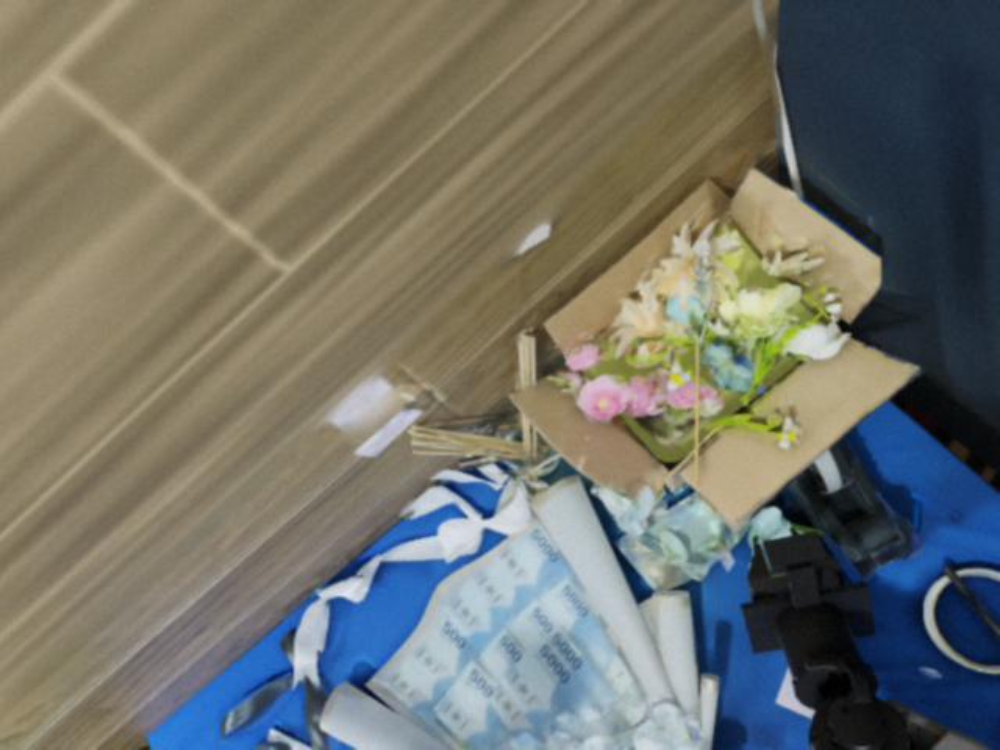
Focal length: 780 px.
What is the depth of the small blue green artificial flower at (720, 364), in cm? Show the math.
Real span: about 4.9 cm
Endpoints: (703, 354), (749, 382)
Apparent span = sqrt((749 - 703)^2 + (382 - 354)^2) = 54 px
Distance from the camera = focal length * real span / apparent span = 780 * 4.9 / 54 = 70.8 cm
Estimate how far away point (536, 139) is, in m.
0.550
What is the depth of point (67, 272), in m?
0.397
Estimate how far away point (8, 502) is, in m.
0.498
